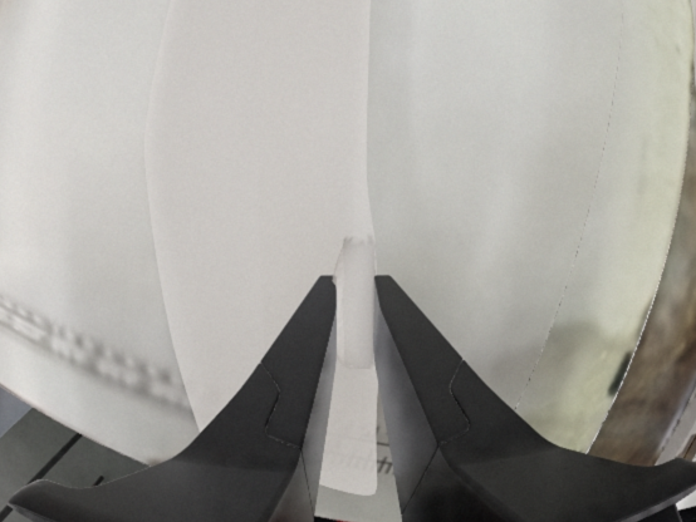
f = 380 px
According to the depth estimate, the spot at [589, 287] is 123 mm from the camera.
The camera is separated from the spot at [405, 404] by 64 mm.
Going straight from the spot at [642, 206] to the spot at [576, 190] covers 36 mm.
